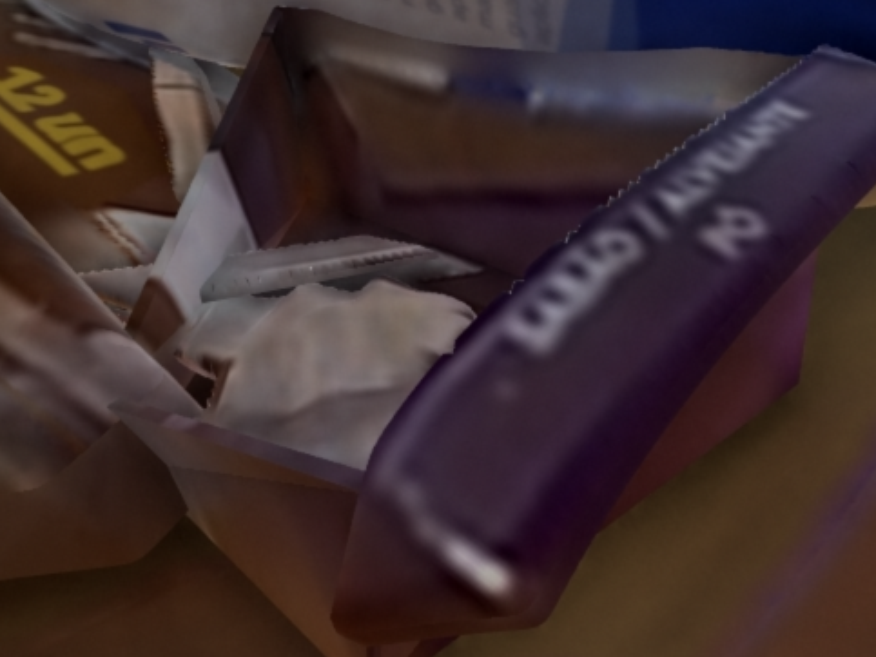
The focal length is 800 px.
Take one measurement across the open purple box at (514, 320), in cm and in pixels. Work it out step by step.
True size ≈ 9.2 cm
Edges: (203, 156), (730, 434)
Size in the image = √((730 − 203)² + (434 − 156)²) = 596 px
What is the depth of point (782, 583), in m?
0.09
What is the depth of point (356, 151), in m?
0.15
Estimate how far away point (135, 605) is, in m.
0.10
